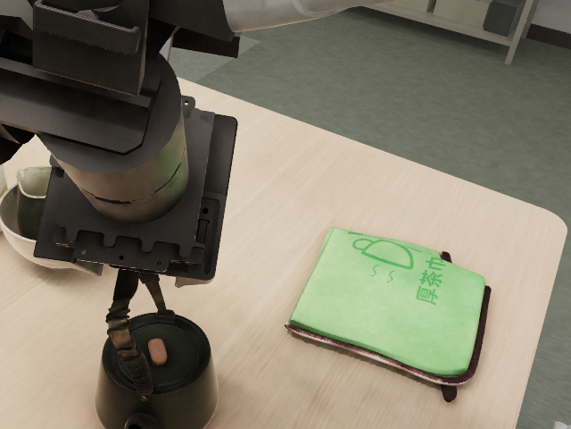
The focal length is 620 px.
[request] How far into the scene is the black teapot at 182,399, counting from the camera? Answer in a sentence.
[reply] The depth at the black teapot at 182,399 is 17.2 in.
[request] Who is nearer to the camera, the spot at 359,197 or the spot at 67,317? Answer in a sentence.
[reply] Between the spot at 359,197 and the spot at 67,317, the lens is nearest to the spot at 67,317.
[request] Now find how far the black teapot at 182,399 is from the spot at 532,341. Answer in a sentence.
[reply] The distance separating the spot at 532,341 and the black teapot at 182,399 is roughly 13.7 in.
